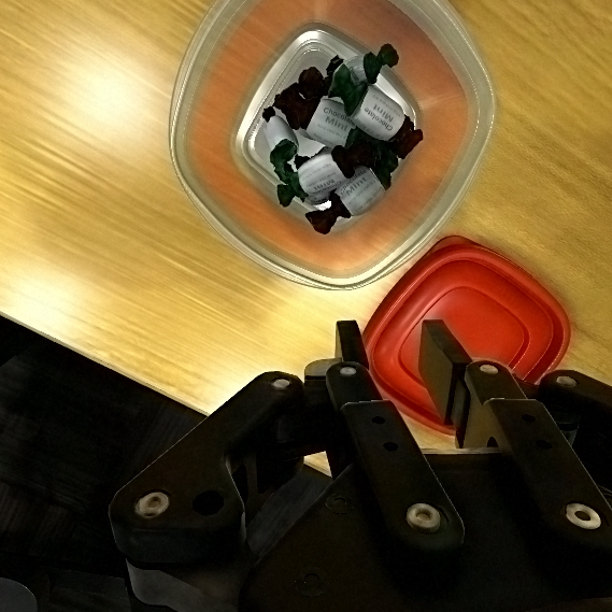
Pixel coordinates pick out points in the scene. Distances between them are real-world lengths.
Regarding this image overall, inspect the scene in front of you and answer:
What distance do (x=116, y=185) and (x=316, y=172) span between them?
115 mm

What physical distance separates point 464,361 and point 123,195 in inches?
8.30

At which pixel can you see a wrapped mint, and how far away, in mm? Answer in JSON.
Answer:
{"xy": [312, 176], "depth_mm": 229}

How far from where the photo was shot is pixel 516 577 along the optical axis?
0.226ft

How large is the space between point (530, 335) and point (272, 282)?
0.159m

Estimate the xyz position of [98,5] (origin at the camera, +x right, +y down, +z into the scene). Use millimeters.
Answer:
(-101, -145, 235)

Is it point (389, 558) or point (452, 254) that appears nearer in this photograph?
point (389, 558)

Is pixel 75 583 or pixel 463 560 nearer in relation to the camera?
pixel 463 560

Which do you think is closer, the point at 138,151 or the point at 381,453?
the point at 381,453

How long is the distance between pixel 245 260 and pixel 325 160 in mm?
79

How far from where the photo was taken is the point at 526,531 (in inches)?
3.03

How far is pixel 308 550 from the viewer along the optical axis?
0.073 metres

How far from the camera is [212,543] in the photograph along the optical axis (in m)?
0.076

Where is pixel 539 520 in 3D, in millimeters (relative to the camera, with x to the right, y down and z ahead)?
(39, 35, 75)

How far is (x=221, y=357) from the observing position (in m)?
0.296

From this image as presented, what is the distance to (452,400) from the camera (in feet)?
0.455

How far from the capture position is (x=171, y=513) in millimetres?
78

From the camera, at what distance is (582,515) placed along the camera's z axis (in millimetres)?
73
